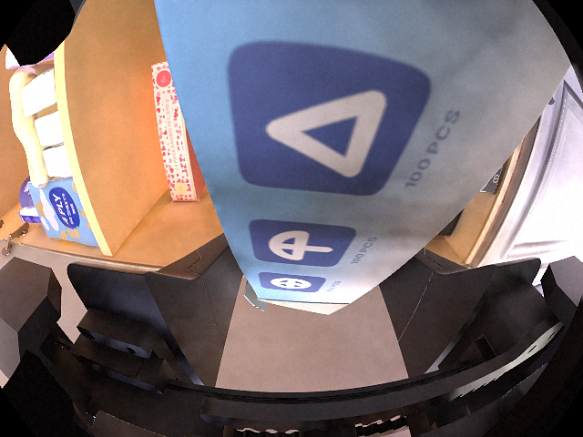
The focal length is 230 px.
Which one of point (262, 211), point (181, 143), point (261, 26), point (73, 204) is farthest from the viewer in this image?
point (181, 143)

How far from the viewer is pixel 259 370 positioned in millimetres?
203

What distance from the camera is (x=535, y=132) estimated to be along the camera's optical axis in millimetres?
168

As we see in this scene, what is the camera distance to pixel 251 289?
148mm

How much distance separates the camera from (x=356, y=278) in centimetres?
8.7

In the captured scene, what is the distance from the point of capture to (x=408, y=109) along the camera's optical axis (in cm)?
2.7

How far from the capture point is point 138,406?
3.0cm

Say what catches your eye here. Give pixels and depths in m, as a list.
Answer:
- slim purple white pack (30, 217): 0.267 m

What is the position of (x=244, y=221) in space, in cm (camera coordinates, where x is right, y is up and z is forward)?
(-1.1, -0.1, 5.6)

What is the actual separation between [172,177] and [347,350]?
0.42 m

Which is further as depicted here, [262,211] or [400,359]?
[400,359]

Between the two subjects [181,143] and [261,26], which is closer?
[261,26]

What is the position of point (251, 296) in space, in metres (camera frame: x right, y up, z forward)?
(-0.027, -0.052, 0.148)

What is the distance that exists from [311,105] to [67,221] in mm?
466

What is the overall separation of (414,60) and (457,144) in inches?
0.69

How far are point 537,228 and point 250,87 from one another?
51.9 centimetres

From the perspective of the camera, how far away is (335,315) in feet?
0.85

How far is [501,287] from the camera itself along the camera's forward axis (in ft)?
0.13
